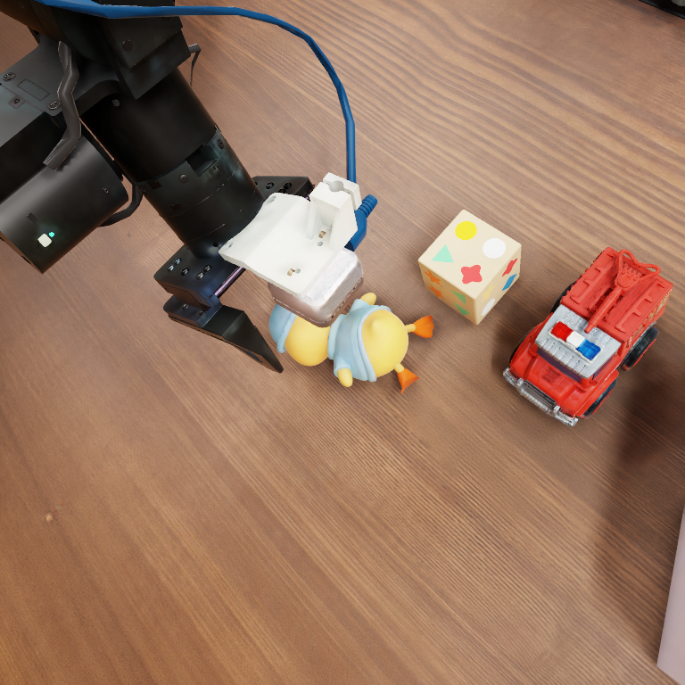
Where along the depth axis is the cream toy cube at (468, 285), counting from the camera? Reply in plain English.
From the lens, the cream toy cube at (468, 285) is about 38 cm away.
Based on this photo, what's the distance between the red toy fire truck at (599, 341) and pixel (474, 127)? Reply in plain English.
The red toy fire truck at (599, 341) and pixel (474, 127) are 24 cm apart.
The red toy fire truck at (599, 341) is less than 20 cm from camera, true?
no
For my depth test, please say which of pixel (352, 239) and pixel (502, 514) is the farther object. Reply in plain English.
Of pixel (352, 239) and pixel (502, 514), the more distant from the viewpoint is pixel (502, 514).
What's the spatial distance between pixel (254, 48) and the cream toy cube at (468, 285)? Reply in plain English.
The actual distance between pixel (254, 48) and the cream toy cube at (468, 285) is close to 37 cm.
which is nearer, pixel (254, 48) or pixel (474, 127)
Reply in plain English.
For pixel (254, 48) versus pixel (474, 127), closer to the camera is pixel (474, 127).
What's the range from the camera to pixel (577, 458)? Reply in plain English.
The depth of pixel (577, 458) is 38 cm.
